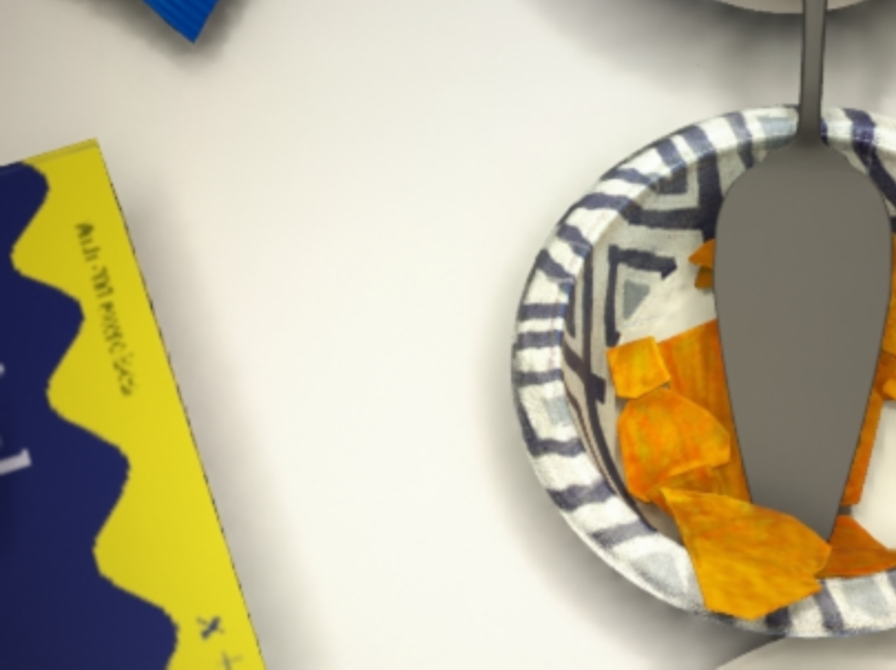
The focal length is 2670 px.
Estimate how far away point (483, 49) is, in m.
0.774
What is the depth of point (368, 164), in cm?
75.6
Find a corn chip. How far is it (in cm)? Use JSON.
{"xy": [784, 562], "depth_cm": 65.3}
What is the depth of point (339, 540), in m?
0.700
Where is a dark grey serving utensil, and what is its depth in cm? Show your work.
Pixel: (828, 250)
Opposite edges: (715, 253), (893, 253)
Apparent size = 893 − 715 = 178 px
Real size ≈ 4.7 cm
Distance from the camera = focal length × real size ÷ apparent size = 2670 × 4.7 ÷ 178 = 70.5 cm
